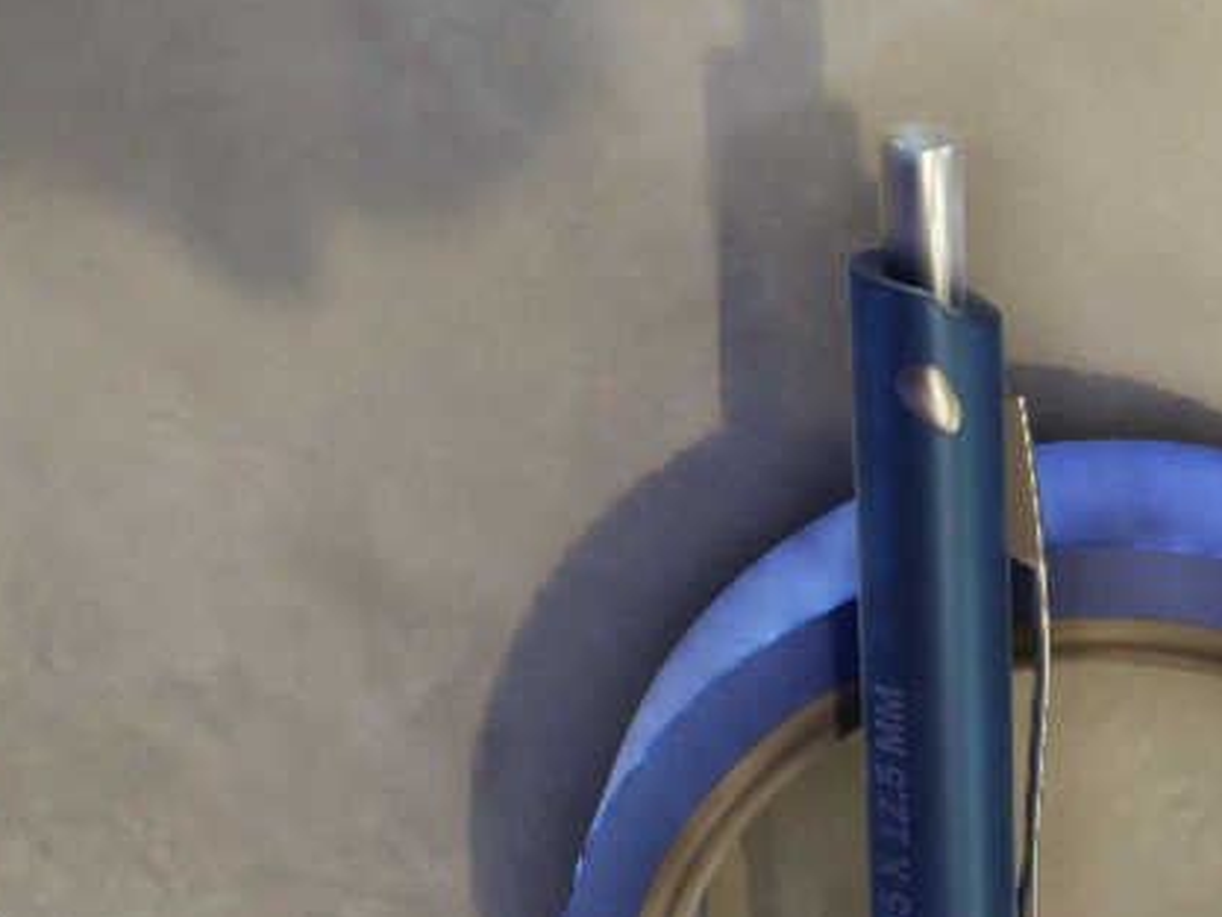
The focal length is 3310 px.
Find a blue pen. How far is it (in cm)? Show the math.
Pixel: (953, 536)
Edge pixels: (863, 754), (1045, 748)
Size in pixels = √((1045 − 863)² + (754 − 748)²) = 182 px
True size ≈ 1.4 cm
Distance from the camera = focal length × true size ÷ size in pixels = 3310 × 1.4 ÷ 182 = 25.5 cm
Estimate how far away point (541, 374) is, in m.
0.29
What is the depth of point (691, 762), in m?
0.27
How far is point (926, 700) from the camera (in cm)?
25.3
